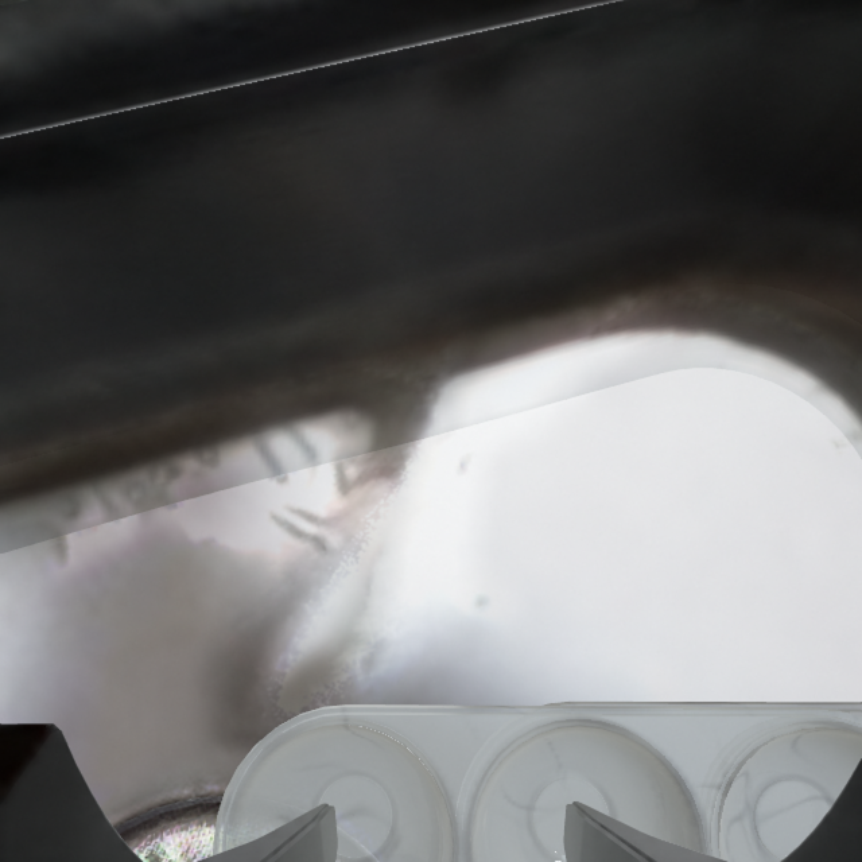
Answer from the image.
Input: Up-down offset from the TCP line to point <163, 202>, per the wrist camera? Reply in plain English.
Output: Approximately 0.119 m up.
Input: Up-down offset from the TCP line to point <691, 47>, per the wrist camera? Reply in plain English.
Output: Approximately 0.143 m up.
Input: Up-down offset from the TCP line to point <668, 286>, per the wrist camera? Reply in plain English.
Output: Approximately 0.092 m up.
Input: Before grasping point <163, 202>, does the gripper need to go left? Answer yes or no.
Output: yes
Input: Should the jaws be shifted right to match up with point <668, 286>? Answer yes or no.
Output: yes
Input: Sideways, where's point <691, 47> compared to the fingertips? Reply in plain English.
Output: Best guess: 0.039 m right.
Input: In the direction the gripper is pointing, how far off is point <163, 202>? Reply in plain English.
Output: 0.018 m forward.
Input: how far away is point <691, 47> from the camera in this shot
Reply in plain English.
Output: The camera is 0.119 m from point <691, 47>.
